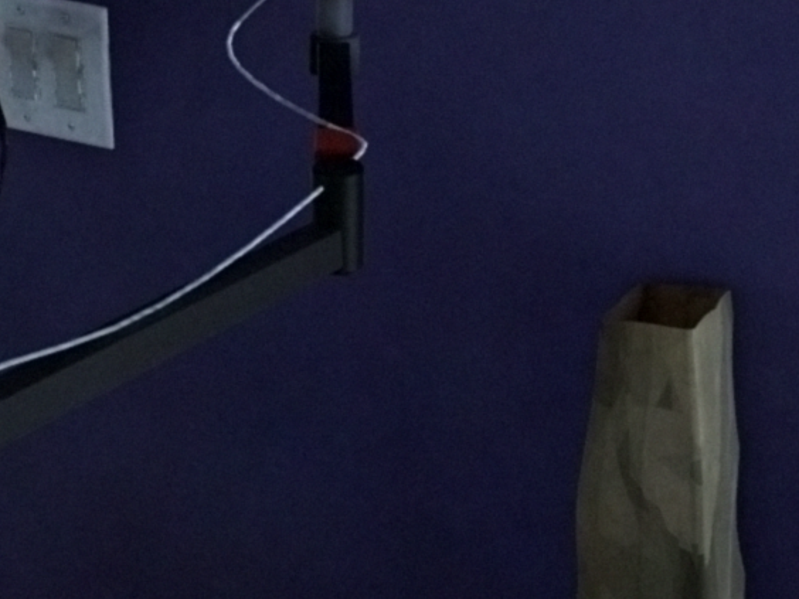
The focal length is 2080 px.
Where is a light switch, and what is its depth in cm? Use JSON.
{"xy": [33, 118], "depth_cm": 179.5}
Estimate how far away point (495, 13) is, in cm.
156.4
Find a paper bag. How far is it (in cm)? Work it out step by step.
Pixel: (648, 561)
Endpoints: (579, 481), (736, 481)
Size in pixels = 736 - 579 = 157 px
Real size: about 11.9 cm
Depth = focal length * real size / size in pixels = 2080 * 11.9 / 157 = 157.7 cm
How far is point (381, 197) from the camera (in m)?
1.667
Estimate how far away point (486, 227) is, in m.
1.632
